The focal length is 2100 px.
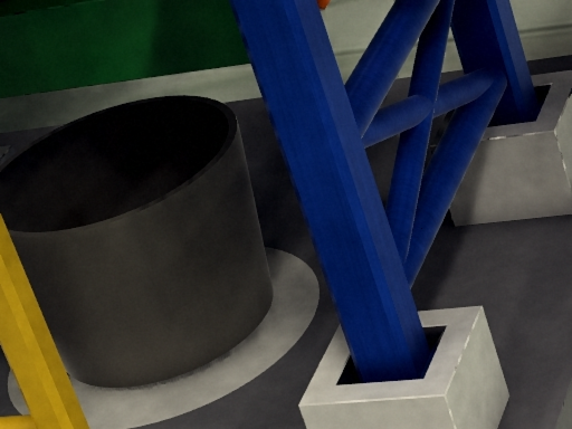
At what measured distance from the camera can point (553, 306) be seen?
0.444 metres

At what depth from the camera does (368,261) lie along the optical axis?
0.387 metres

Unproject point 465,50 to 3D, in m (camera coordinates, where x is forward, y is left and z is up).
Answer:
(0.473, -0.040, 0.037)

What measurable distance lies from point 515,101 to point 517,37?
0.015 metres

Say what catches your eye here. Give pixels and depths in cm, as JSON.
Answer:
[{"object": "trestle", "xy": [380, 324], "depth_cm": 39.4}]

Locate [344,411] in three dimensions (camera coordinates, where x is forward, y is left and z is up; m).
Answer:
(0.396, -0.011, -0.037)

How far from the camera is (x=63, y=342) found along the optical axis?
467 mm

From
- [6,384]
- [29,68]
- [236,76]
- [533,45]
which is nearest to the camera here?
[29,68]

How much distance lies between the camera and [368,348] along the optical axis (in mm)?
397

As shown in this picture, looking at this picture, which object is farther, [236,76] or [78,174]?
[236,76]

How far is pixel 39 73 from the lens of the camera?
0.421m

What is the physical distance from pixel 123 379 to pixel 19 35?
0.088 meters

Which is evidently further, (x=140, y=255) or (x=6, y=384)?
(x=6, y=384)

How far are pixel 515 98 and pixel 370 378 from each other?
0.330ft

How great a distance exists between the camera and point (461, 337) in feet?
1.318

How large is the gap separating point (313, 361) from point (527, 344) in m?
0.049

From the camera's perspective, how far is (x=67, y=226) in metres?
0.497

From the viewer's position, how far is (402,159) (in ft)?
1.380
